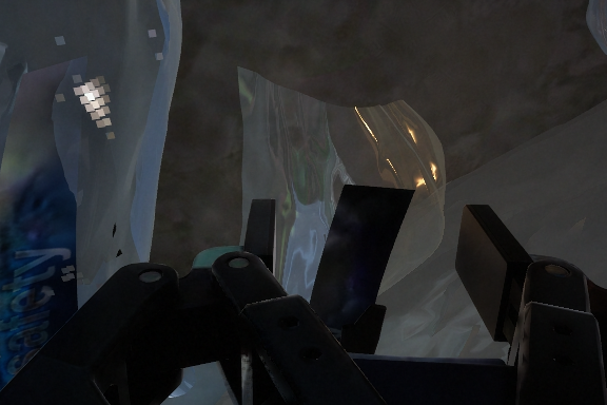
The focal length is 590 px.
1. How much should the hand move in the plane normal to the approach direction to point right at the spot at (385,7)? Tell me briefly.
You'd go 0.3 centimeters to the right and 6.1 centimeters up.
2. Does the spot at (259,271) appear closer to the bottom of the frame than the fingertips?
Yes.
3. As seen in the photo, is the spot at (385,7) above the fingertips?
Yes.
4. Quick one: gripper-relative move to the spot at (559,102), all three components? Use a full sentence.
It's 6.4 centimeters to the right, 3.1 centimeters up and 2.9 centimeters forward.
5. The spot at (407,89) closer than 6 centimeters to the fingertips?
Yes.
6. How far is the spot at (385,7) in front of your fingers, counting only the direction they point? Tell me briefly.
About 1.4 centimeters.
